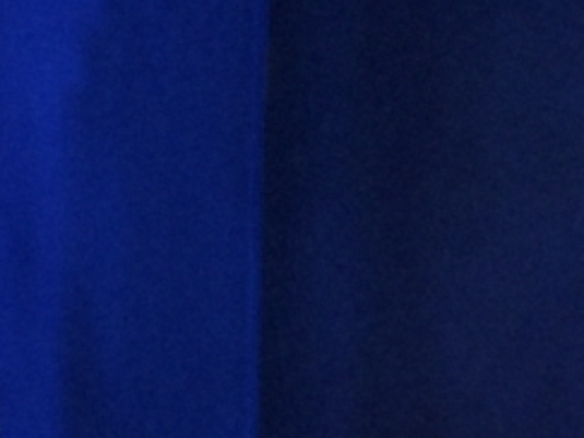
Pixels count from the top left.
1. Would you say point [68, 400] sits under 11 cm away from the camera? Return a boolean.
False
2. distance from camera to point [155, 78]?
About 22.2 cm.
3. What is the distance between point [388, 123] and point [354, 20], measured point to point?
About 1.5 cm.
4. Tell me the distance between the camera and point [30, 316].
About 17.6 cm.
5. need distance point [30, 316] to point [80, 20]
About 3.1 cm.
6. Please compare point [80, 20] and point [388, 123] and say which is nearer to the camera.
Point [80, 20].
